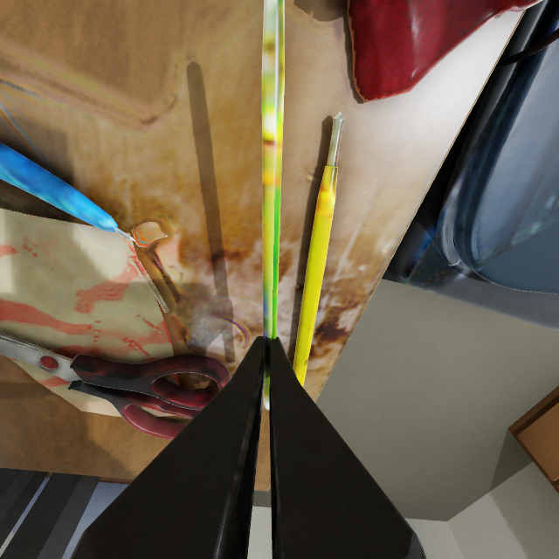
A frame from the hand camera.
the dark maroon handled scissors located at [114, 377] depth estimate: 0.15 m
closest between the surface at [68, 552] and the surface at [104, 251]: the surface at [104, 251]
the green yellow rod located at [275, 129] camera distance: 0.06 m
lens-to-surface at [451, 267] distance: 0.25 m
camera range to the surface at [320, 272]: 0.12 m
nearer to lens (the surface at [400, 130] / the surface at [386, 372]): the surface at [400, 130]
